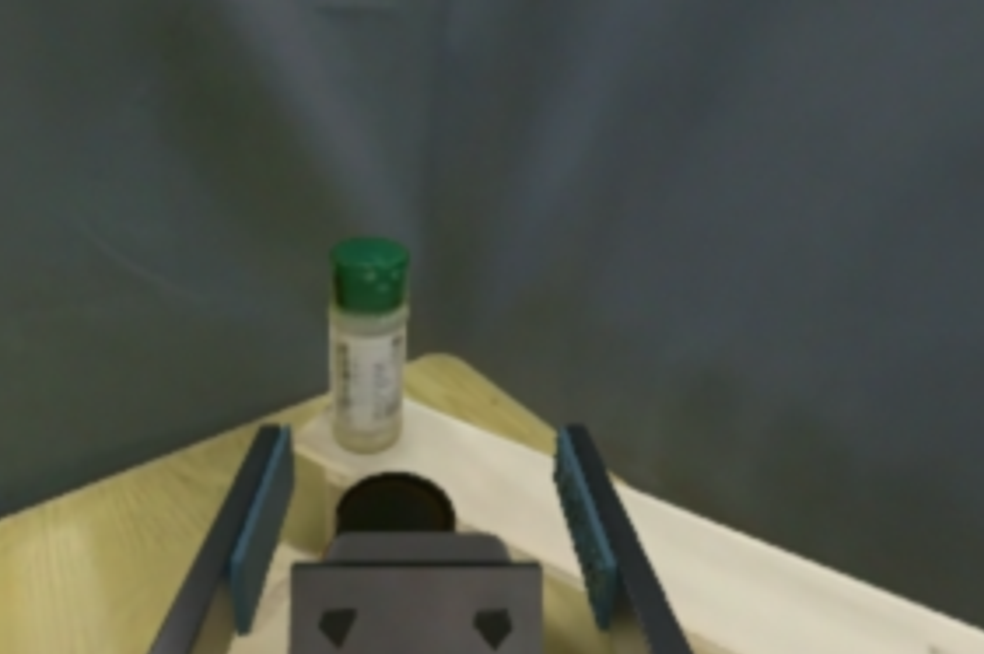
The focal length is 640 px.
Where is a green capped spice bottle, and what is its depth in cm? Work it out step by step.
Pixel: (369, 344)
Edge pixels: (333, 379), (402, 379)
Apparent span = 402 - 333 = 69 px
True span: about 3.1 cm
Depth = focal length * true span / apparent span = 640 * 3.1 / 69 = 28.8 cm
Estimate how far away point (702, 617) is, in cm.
23.7
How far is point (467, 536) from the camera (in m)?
0.084
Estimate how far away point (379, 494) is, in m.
0.230
